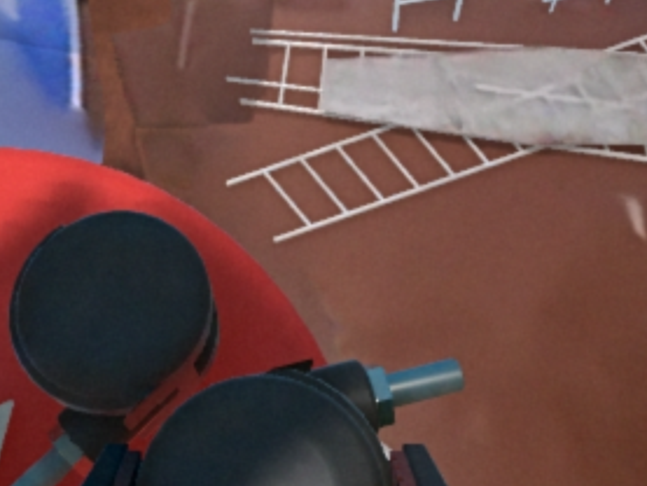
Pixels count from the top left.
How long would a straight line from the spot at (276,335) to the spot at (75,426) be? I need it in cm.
Roughly 6.6 centimetres.
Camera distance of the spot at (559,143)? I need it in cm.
75.4 centimetres.
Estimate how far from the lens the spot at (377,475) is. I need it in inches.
About 6.3 inches from the camera.
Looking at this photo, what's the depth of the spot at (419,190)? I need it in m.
Around 0.754 metres.
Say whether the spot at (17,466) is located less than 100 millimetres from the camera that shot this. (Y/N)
N
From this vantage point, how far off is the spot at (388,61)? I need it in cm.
About 77.8 centimetres.
